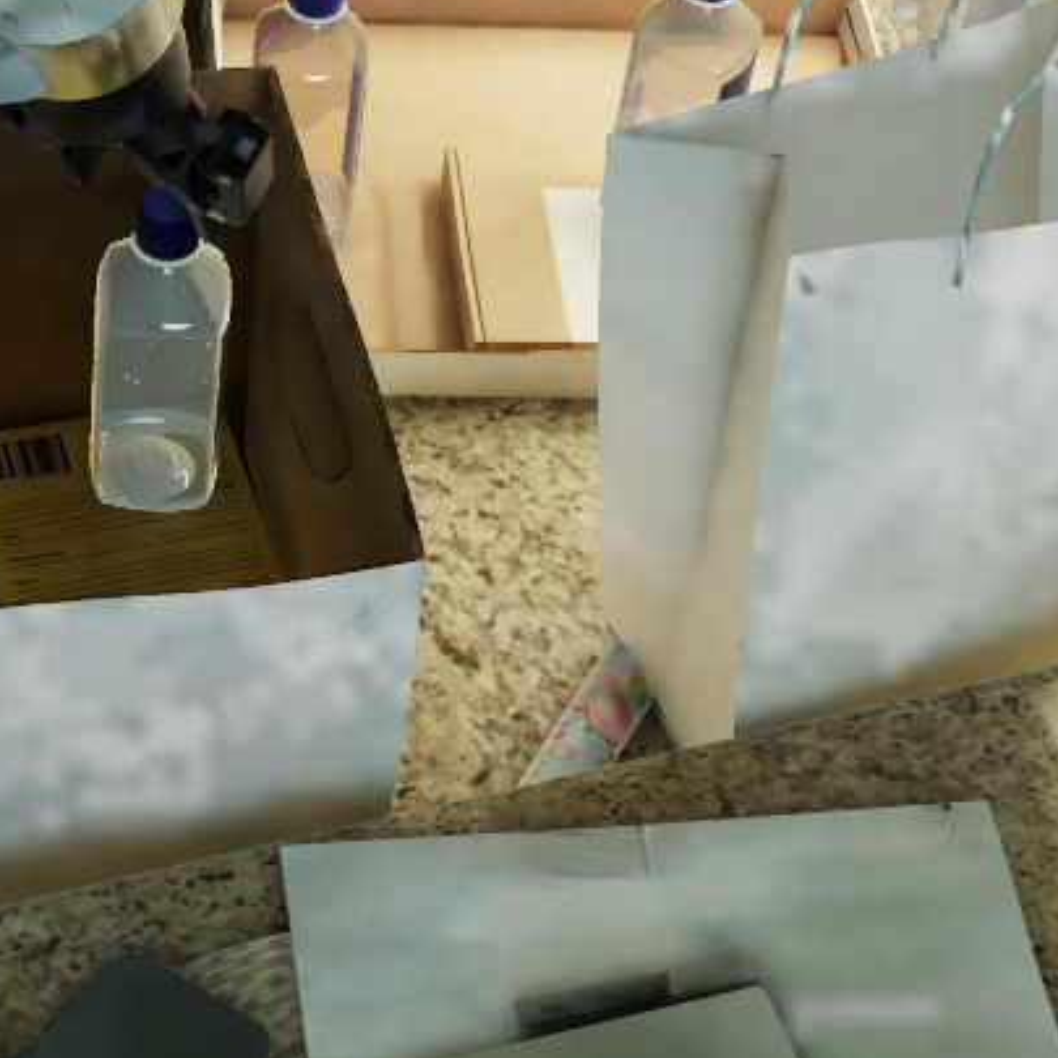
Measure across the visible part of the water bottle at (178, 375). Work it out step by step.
True size: about 6.1 cm
Edges: (94, 370), (224, 378)
Apparent size = sqrt((224 - 94)^2 + (378 - 370)^2) = 130 px
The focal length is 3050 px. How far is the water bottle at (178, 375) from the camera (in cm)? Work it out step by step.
Depth = focal length * true size / apparent size = 3050 * 6.1 / 130 = 143.1 cm
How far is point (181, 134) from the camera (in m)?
1.266
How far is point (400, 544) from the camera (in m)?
1.249
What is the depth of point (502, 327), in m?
1.649
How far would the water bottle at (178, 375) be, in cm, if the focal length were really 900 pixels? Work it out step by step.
Depth = focal length * true size / apparent size = 900 * 6.1 / 130 = 42.2 cm
